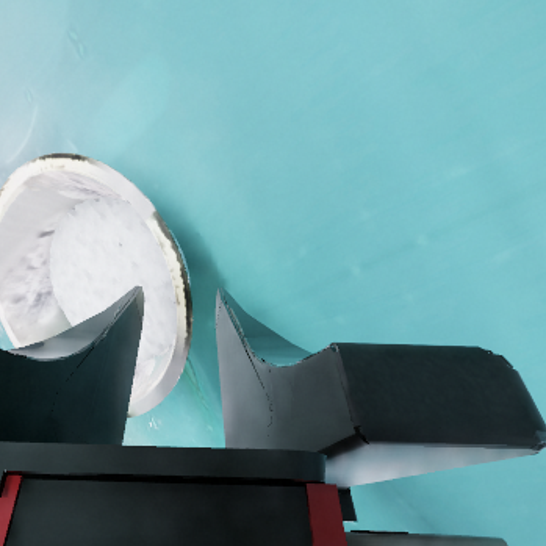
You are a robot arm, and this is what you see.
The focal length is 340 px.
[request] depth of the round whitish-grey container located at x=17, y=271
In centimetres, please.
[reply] 17.6
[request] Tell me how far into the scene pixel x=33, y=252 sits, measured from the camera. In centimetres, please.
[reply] 18.0
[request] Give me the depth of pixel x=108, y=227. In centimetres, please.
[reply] 17.4
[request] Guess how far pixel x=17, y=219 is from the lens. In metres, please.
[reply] 0.163
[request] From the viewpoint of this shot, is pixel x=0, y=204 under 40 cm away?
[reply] Yes.
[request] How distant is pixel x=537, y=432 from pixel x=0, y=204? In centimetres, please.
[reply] 21.1
